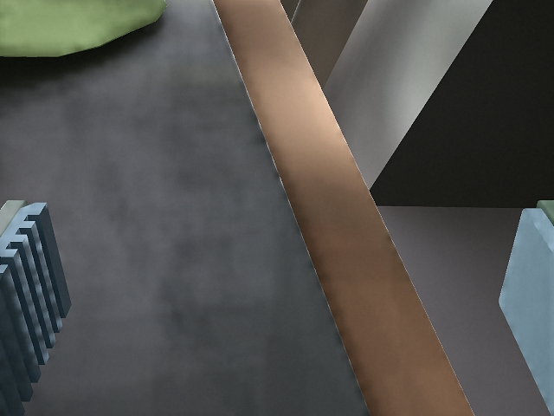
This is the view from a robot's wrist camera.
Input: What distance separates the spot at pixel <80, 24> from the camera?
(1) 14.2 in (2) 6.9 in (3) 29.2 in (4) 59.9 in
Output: 1
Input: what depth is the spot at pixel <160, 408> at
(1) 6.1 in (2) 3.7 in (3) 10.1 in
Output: 3
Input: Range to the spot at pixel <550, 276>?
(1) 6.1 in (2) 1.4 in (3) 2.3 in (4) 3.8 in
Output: 4
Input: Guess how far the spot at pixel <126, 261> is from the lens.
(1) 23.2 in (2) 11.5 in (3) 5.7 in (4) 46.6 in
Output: 2
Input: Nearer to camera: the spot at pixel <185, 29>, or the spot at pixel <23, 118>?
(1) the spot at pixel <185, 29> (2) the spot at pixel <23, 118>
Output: 2
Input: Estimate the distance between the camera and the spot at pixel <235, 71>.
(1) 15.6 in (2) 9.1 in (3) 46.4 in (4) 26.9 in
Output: 1
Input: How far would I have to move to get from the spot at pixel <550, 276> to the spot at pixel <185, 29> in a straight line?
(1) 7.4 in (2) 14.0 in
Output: 2
